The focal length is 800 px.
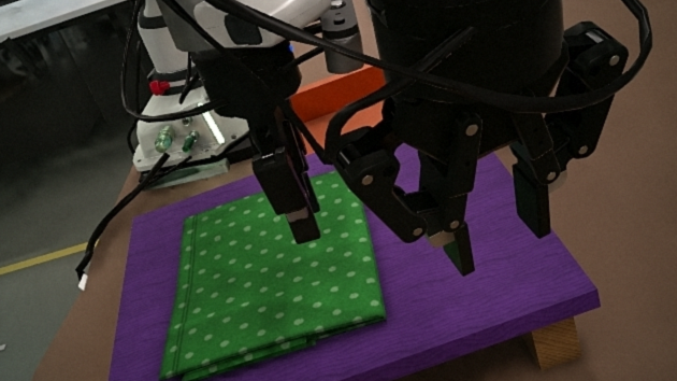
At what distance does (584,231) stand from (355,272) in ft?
0.911

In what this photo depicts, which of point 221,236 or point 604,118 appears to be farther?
point 221,236

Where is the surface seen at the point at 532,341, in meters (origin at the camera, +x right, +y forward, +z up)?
(0.177, 0.729, -0.137)

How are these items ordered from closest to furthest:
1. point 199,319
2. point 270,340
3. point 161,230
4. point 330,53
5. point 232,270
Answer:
point 330,53 → point 270,340 → point 199,319 → point 232,270 → point 161,230

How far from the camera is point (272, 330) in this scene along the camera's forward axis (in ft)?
2.447

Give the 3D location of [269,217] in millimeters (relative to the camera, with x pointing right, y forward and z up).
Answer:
(-80, 926, -32)

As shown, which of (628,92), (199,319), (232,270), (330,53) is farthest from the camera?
(628,92)

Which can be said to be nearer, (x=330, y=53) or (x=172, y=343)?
(x=330, y=53)

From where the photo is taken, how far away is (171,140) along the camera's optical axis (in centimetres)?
128.0

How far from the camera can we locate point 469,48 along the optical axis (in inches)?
11.17

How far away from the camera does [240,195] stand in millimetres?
1024

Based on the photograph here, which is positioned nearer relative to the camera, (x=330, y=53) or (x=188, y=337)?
(x=330, y=53)

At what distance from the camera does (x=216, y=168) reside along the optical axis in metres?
1.298

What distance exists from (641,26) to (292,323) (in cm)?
50.8

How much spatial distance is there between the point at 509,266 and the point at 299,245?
0.236 metres

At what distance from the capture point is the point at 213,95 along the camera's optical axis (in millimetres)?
615

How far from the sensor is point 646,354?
0.718 meters

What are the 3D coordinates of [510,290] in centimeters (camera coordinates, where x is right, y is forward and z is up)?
(15.3, 71.1, -8.8)

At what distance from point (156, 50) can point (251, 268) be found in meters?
0.541

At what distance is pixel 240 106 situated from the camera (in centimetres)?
60.7

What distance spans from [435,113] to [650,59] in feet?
3.145

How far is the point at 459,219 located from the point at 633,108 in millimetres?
794

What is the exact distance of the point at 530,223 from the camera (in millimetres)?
413
